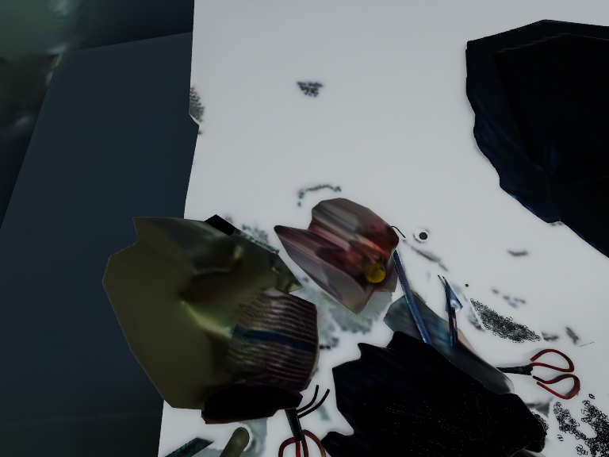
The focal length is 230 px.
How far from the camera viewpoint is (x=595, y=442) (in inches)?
19.07

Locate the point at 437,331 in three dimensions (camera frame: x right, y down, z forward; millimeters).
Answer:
(329, 254, 563)

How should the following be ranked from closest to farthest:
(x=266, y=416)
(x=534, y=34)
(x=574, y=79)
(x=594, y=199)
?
(x=266, y=416), (x=594, y=199), (x=574, y=79), (x=534, y=34)

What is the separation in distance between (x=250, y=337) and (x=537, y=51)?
1.278 m

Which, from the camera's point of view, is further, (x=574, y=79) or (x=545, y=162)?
(x=574, y=79)

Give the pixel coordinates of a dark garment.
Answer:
(569, 199)

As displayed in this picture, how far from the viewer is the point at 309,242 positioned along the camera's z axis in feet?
1.978

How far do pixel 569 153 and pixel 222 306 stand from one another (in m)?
1.049

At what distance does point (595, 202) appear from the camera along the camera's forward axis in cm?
63.2

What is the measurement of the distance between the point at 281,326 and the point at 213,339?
0.573 feet

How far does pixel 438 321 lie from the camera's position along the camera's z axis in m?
0.574

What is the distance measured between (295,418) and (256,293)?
300mm

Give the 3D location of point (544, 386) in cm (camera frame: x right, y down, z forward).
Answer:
(52.7, 34.7, 49.9)

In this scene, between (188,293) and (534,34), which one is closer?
(188,293)

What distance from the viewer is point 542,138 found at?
660 millimetres

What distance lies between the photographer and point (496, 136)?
0.704m

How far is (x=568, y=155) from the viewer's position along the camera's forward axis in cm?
64.2

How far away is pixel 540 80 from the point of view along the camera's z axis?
0.724 m

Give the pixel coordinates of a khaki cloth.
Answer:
(185, 332)
